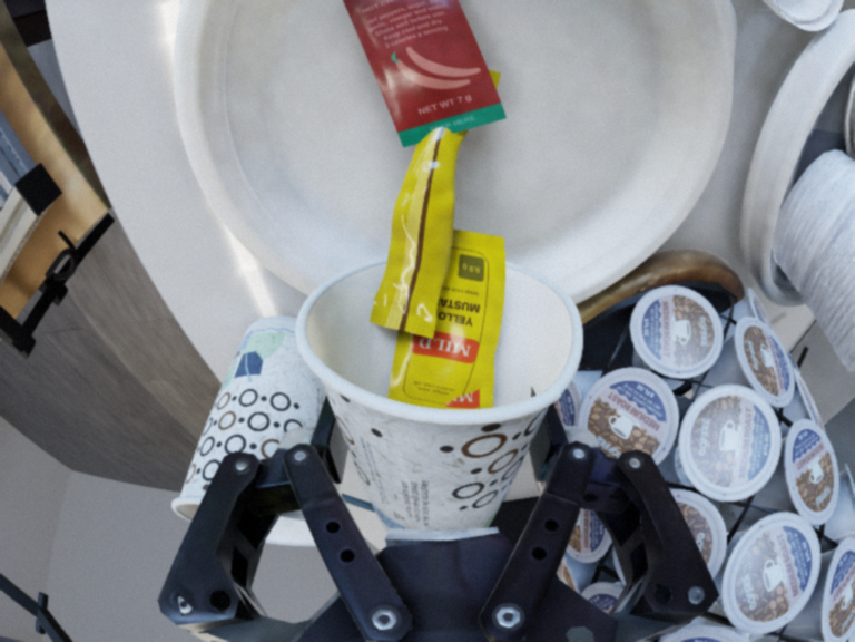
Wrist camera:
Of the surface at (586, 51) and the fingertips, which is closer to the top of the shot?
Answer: The surface at (586, 51)
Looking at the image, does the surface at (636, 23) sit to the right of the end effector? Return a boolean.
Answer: True
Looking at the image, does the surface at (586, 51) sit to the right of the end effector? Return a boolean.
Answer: True
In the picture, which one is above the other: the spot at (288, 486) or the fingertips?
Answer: The fingertips
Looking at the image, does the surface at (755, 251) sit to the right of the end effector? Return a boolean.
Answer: True
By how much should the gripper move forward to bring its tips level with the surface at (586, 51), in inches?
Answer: Roughly 0.9 inches
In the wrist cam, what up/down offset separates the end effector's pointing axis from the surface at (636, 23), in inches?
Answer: Up: 6.0 inches
